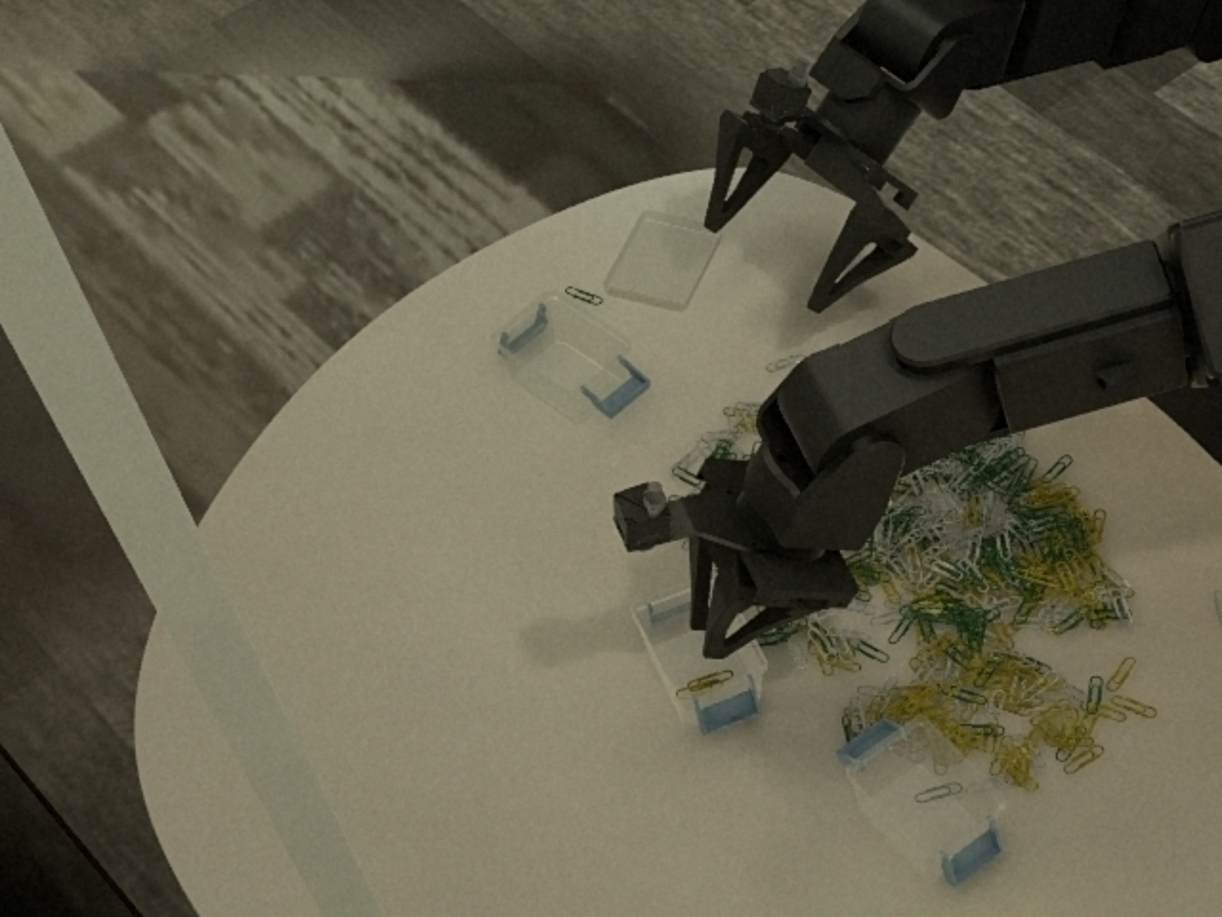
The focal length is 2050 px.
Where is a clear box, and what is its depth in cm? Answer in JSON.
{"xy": [705, 705], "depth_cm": 121.5}
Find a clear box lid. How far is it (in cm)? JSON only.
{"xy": [673, 276], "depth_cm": 144.3}
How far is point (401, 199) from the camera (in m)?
2.339
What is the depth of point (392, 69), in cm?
246.4
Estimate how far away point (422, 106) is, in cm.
242.8
